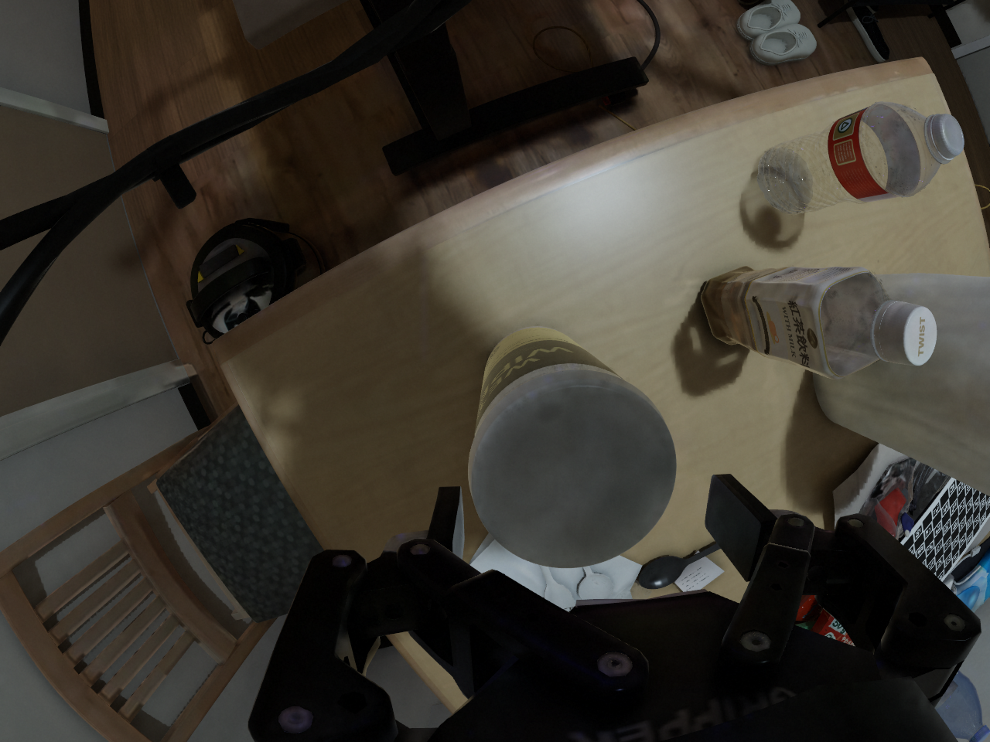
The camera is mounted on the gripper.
fingertip offset to the clear bottle located at (815, 324) (mm; positive means right and down and forward)	143, -59, 64
gripper advance to level with point (629, 310) (mm)	225
point (670, 273) forward separation from the fingertips along the gripper's axis (mm)	225
in-plane offset from the gripper's centerline to point (629, 310) (mm; positive means right and down)	77, -53
tool-frame move to point (551, 453) (mm; positive means right and down and forward)	-11, -11, 11
point (670, 273) offset above or below gripper aim (wrist camera) (mm; use signs: + is down)	-85
point (670, 273) offset from gripper (L/R) (mm; use signs: + is right)	113
